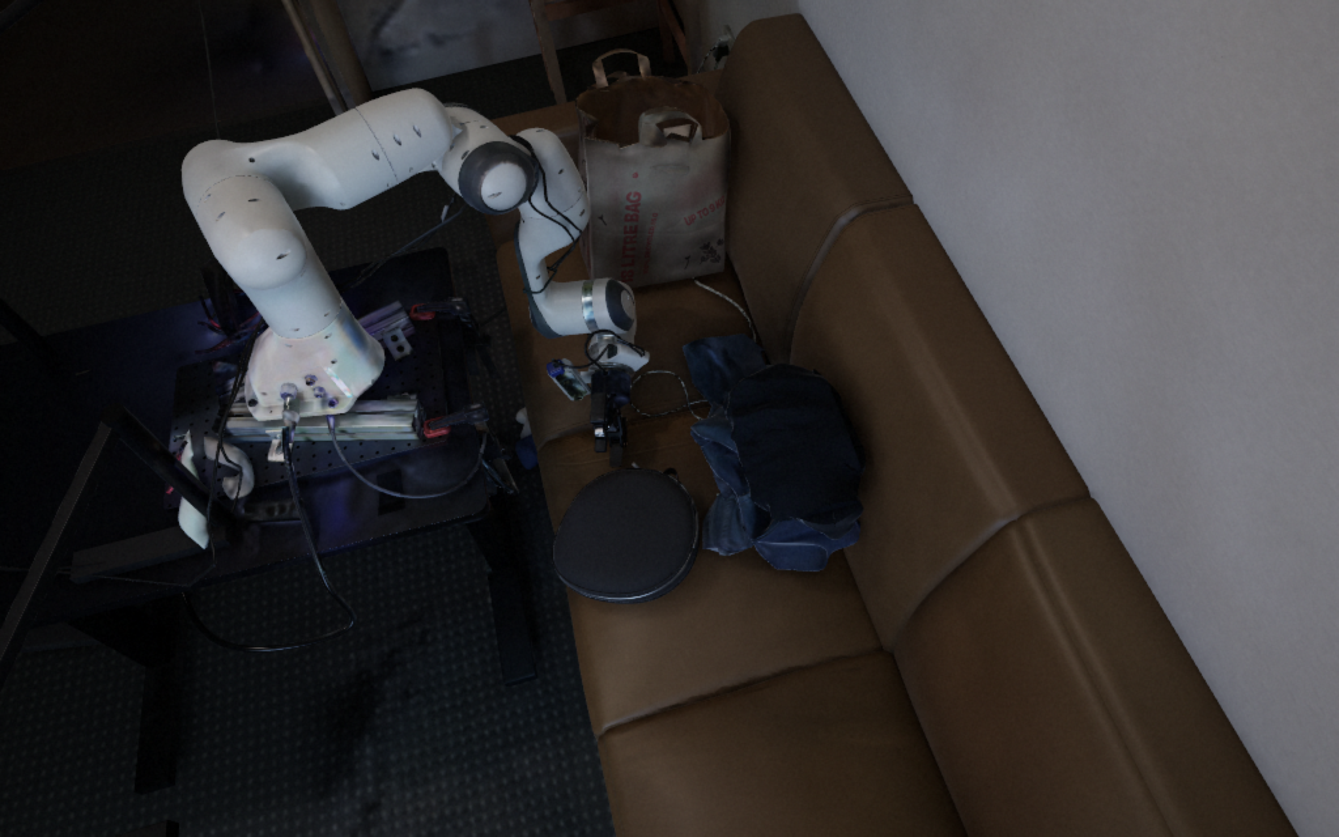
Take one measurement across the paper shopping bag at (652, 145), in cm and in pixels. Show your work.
True size ≈ 43.3 cm
Opposite edges: (650, 69), (658, 283)
Size in the image = √((658 − 650)² + (283 − 69)²) = 214 px
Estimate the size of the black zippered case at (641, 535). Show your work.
True size ≈ 24.0 cm
Opposite edges: (560, 522), (699, 545)
Size in the image = √((699 − 560)² + (545 − 522)²) = 141 px
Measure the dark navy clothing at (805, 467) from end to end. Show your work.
True size ≈ 29.8 cm
Opposite edges: (772, 366), (828, 537)
Size in the image = √((828 − 772)² + (537 − 366)²) = 180 px
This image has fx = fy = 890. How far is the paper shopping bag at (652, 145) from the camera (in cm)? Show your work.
Depth = focal length × true size ÷ size in the image = 890 × 43.3 ÷ 214 = 180.1 cm
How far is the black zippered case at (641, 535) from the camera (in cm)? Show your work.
Depth = focal length × true size ÷ size in the image = 890 × 24.0 ÷ 141 = 151.5 cm
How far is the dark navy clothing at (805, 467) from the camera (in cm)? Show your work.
Depth = focal length × true size ÷ size in the image = 890 × 29.8 ÷ 180 = 147.3 cm
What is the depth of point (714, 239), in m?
1.856
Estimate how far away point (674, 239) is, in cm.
182.6
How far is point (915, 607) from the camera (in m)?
1.357
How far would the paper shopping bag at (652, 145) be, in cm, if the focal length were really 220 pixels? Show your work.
Depth = focal length × true size ÷ size in the image = 220 × 43.3 ÷ 214 = 44.5 cm
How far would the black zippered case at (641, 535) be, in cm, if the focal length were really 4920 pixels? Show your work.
Depth = focal length × true size ÷ size in the image = 4920 × 24.0 ÷ 141 = 837.4 cm
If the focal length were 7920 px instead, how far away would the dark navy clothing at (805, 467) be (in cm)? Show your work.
Depth = focal length × true size ÷ size in the image = 7920 × 29.8 ÷ 180 = 1311.2 cm
